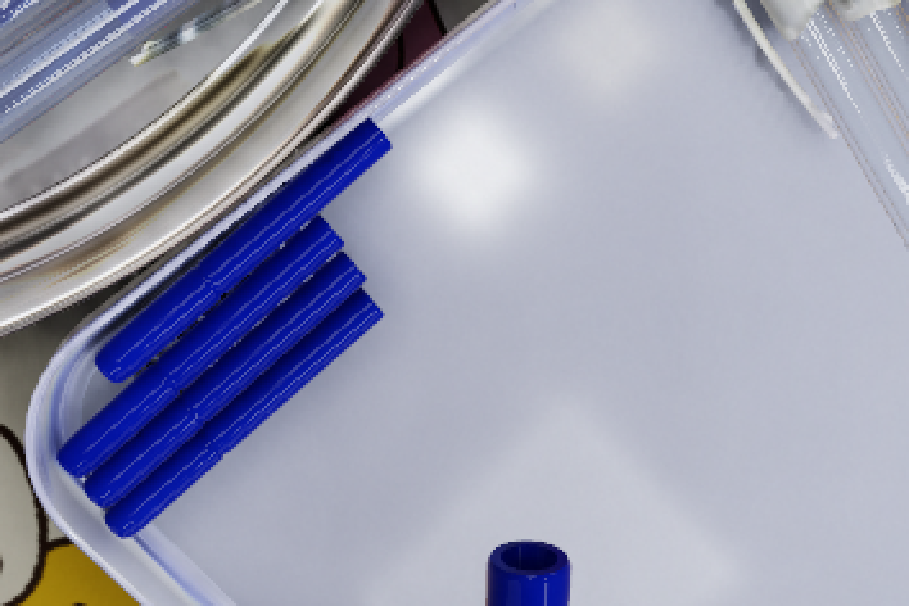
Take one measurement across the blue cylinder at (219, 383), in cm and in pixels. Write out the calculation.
True size ≈ 5.6 cm
Endpoints: (89, 500), (354, 264)
Apparent size = √((354 − 89)² + (500 − 264)²) = 355 px
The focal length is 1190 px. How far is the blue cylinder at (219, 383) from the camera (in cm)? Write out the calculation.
Distance = focal length × true size ÷ apparent size = 1190 × 5.6 ÷ 355 = 18.8 cm
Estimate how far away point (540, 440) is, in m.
0.214
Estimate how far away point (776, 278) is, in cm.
21.4
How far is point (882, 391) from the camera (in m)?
0.231
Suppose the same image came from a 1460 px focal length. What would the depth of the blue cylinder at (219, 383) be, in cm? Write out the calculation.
Distance = focal length × true size ÷ apparent size = 1460 × 5.6 ÷ 355 = 23.0 cm
